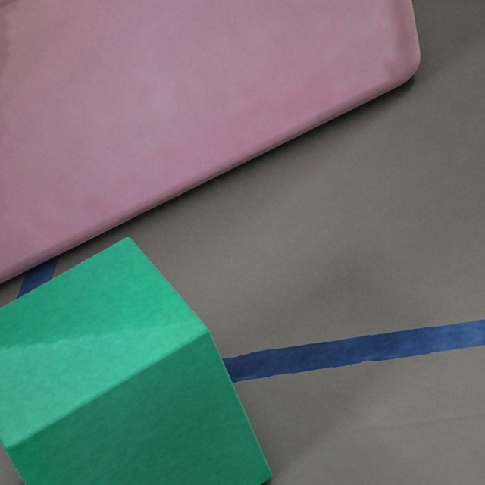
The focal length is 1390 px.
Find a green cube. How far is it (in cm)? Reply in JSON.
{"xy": [70, 405], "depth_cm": 29.6}
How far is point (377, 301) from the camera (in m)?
0.37
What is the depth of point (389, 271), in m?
0.38
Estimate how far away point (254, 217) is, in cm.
41.7
